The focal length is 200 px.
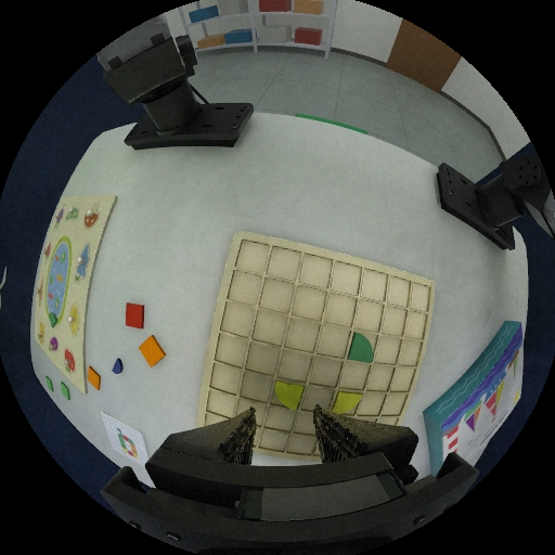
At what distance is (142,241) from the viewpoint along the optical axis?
0.19 meters

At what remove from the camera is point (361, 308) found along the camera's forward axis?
17.3 cm

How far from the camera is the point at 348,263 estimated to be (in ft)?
0.58

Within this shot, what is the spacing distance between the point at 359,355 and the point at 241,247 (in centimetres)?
14.9

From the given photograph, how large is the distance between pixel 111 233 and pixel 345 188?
11.68 inches

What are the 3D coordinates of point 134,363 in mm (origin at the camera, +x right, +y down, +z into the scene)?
(-162, 98, 170)

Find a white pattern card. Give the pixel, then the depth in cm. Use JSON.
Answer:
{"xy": [130, 444], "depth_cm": 15.2}

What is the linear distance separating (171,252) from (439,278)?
0.30 meters

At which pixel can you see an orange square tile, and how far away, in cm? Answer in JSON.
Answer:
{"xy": [147, 350], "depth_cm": 16.8}

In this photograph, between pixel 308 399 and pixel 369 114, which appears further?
pixel 369 114

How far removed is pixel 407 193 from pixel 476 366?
0.820 feet

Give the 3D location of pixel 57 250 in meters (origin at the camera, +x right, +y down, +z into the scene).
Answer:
(-0.382, -0.046, 0.189)

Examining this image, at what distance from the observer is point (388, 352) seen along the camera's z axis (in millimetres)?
166

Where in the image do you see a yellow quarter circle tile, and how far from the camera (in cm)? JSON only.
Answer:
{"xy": [291, 401], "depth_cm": 15.7}

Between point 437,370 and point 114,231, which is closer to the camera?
point 437,370

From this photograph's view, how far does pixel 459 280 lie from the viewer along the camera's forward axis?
176mm

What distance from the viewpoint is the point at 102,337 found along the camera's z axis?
0.17 m

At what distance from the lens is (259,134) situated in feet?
0.68

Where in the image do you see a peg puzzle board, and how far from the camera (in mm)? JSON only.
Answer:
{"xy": [65, 262], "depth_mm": 185}

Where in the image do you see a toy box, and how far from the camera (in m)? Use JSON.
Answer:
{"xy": [452, 412], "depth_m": 0.119}

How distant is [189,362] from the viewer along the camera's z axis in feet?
0.56

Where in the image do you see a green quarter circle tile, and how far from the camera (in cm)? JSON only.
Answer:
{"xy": [357, 349], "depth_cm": 16.3}

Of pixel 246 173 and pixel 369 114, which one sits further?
pixel 369 114
